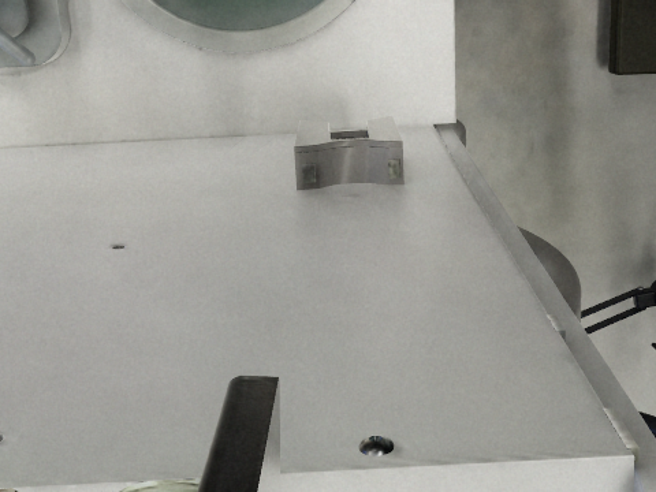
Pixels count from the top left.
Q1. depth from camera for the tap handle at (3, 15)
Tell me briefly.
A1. The camera is 508 mm from the tap handle at (3, 15).

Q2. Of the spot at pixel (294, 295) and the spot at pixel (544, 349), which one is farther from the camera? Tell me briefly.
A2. The spot at pixel (294, 295) is deeper.

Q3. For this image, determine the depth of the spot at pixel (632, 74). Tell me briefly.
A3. Somewhere near 974 mm.

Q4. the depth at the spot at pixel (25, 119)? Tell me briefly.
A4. Maybe 570 mm.

